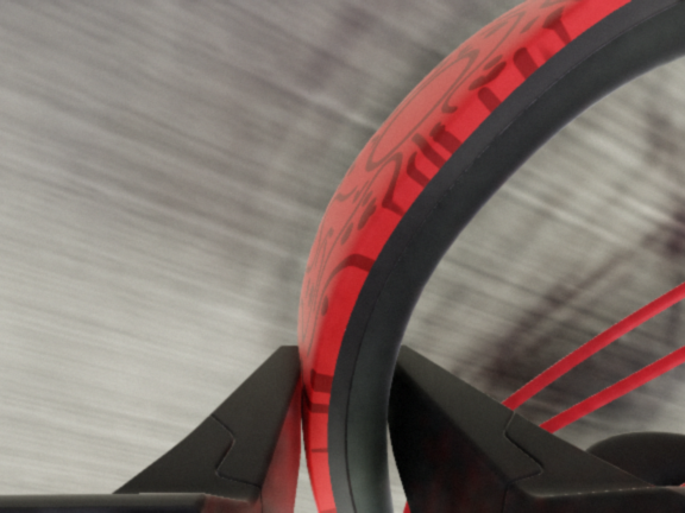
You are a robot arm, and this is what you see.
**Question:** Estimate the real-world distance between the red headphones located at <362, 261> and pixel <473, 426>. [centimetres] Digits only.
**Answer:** 2.7

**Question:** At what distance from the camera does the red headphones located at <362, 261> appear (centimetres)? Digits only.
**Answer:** 7.8

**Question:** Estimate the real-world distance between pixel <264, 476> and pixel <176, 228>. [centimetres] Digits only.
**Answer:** 7.8

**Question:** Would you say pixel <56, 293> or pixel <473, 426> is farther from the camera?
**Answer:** pixel <56, 293>

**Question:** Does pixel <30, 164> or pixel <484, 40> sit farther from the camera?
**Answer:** pixel <30, 164>

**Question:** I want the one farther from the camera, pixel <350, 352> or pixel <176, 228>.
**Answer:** pixel <176, 228>

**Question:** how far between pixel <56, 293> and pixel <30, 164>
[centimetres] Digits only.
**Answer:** 3.2

